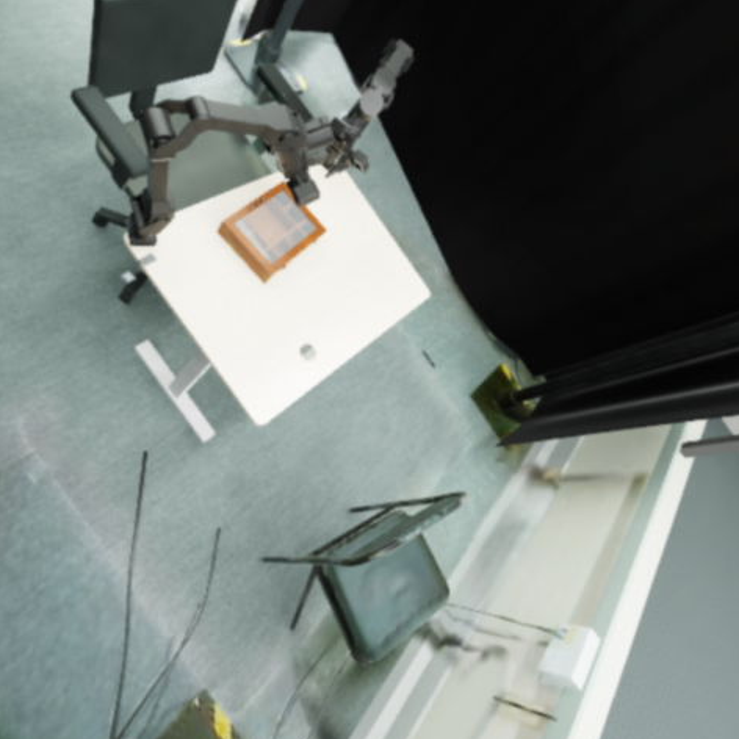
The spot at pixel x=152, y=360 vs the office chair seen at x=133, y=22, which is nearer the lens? The office chair seen at x=133, y=22, it seems.
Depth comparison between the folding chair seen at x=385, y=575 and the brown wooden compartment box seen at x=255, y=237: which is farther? That's the folding chair.
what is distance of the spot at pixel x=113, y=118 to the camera Looks like 3.8ft.
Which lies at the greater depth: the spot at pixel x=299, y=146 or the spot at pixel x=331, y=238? The spot at pixel x=331, y=238 lies farther out.
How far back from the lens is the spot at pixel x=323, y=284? I'd say 4.8ft.
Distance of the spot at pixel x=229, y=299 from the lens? It's about 4.2ft away.
